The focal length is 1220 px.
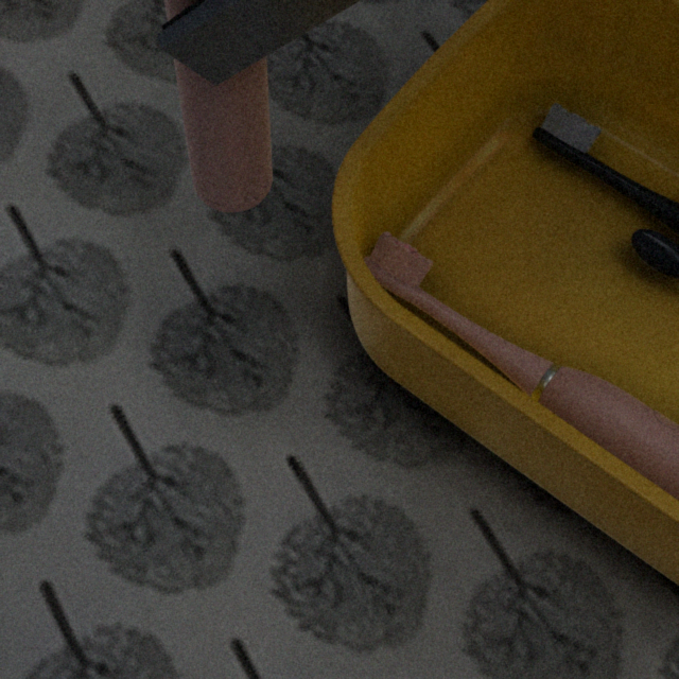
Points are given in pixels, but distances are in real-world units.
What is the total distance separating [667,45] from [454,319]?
0.406 feet

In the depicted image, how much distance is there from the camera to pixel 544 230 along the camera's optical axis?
1.452ft

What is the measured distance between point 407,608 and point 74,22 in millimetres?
262

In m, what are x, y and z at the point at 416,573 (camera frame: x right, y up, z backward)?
(0.025, -0.075, -0.388)

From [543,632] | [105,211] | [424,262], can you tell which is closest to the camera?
[543,632]

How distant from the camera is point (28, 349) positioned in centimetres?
41.6

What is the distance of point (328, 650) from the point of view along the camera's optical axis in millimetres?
376

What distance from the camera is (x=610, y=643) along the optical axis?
38.1 cm

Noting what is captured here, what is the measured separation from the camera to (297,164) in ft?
1.488

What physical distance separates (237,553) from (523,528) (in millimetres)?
93

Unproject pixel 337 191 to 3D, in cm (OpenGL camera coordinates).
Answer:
(0.0, 4.5, -37.1)

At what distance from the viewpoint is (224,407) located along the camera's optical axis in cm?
41.0

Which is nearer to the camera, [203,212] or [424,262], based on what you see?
[424,262]

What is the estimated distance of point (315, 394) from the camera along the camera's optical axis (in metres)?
0.414

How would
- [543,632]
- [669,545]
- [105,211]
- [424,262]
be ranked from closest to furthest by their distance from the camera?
[669,545] < [543,632] < [424,262] < [105,211]

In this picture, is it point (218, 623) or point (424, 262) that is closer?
point (218, 623)

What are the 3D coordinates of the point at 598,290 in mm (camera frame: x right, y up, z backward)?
(92, 18, -433)

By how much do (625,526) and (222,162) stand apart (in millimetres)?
163

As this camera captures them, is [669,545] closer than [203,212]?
Yes

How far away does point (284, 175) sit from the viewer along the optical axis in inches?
17.76

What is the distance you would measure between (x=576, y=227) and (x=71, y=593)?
0.715 feet

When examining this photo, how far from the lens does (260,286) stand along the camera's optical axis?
430 mm

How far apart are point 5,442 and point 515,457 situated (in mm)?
166
